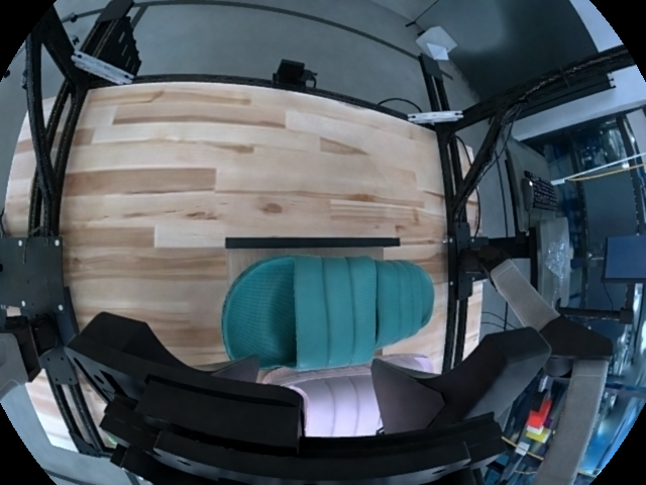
Can you measure the surface at (121, 136) to the plastic bag at (556, 263)?
Answer:
47.4 inches
The surface at (236, 150) and the plastic bag at (556, 263): which is further from the camera?
Answer:
The plastic bag at (556, 263)
how far away is the surface at (121, 136) from the camera in this shot
Answer:
12.1 inches
Can you tell me whether the surface at (169, 45) or the surface at (263, 230) is closer to the camera?
Answer:
The surface at (263, 230)
Straight-line distance, the surface at (295, 169) to the surface at (273, 207)?
Answer:
3.3 inches
I want to know how far the surface at (295, 169) is from the camera.
Answer:
17.1 inches
